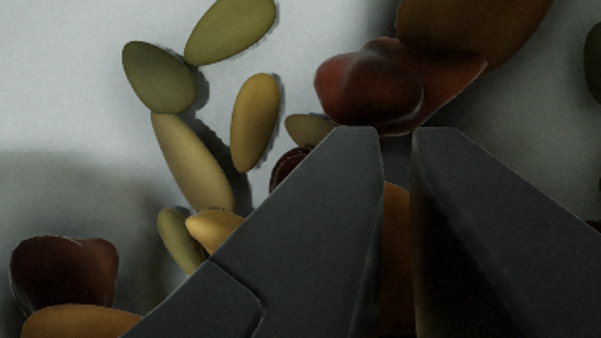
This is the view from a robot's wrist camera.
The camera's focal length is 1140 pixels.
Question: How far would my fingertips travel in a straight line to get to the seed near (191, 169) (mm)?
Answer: 23 mm

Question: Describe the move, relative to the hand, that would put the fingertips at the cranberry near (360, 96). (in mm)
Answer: 3 mm left, 5 mm up, 8 mm forward

